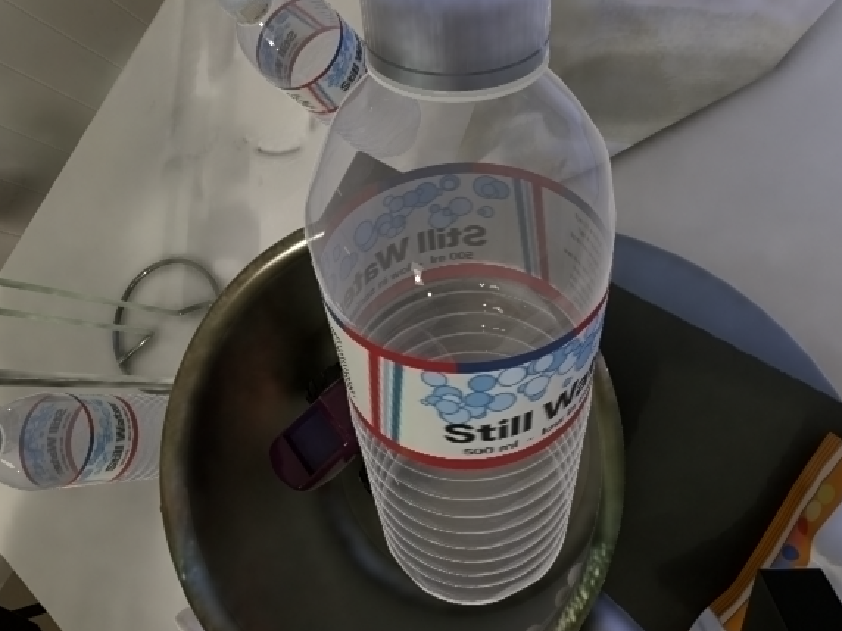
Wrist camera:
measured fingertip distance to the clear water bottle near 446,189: 5.2 centimeters
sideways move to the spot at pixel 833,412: 13.6 centimeters to the right
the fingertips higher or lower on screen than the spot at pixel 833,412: lower
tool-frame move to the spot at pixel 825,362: 23.1 centimeters to the right, 15.1 centimeters down and 29.5 centimeters forward
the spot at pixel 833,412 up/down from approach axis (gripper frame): 6.9 centimeters down
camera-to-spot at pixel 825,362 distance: 41.8 centimeters
